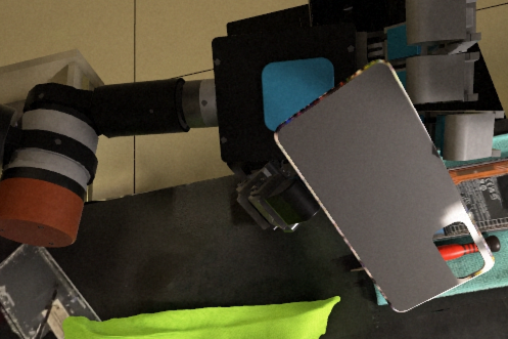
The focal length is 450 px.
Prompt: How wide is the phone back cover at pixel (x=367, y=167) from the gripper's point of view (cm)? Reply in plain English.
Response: Probably around 7.1 cm.

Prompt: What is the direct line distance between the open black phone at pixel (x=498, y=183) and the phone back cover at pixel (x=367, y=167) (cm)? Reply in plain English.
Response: Around 23.6 cm.

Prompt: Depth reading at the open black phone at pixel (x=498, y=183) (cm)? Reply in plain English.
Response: Close to 42.1 cm.

